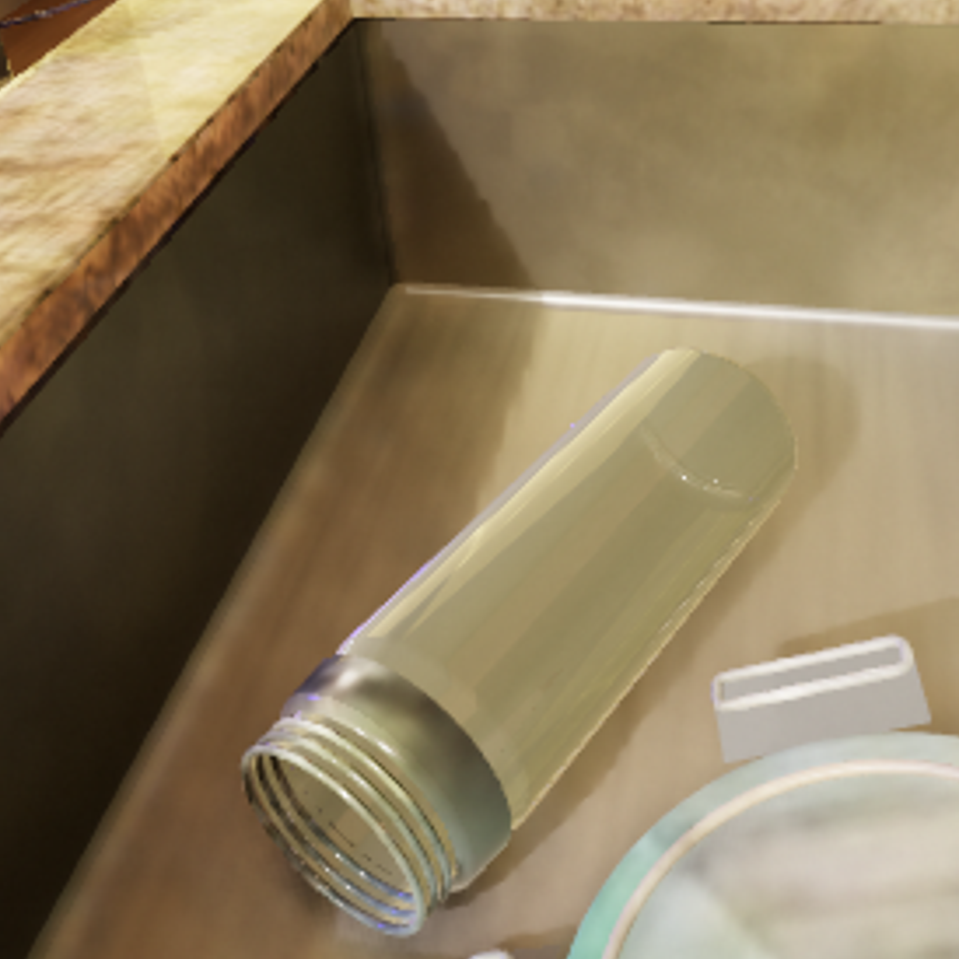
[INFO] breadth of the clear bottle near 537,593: 6.5 centimeters
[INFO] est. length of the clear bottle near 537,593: 20.7 centimeters
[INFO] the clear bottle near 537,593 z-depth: 33.9 centimeters
